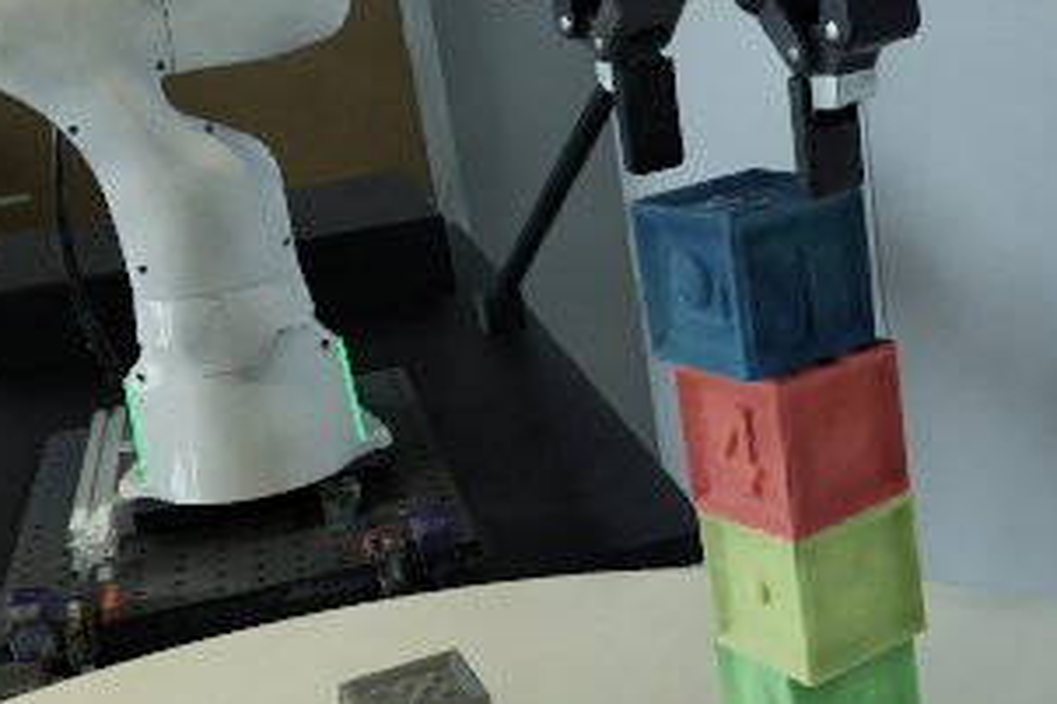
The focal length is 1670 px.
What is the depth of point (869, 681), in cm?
59.4
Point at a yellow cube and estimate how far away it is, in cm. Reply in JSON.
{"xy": [838, 621], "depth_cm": 56.1}
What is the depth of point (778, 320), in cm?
52.5
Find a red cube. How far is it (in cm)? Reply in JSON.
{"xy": [848, 446], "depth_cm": 54.5}
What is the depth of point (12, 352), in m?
1.676
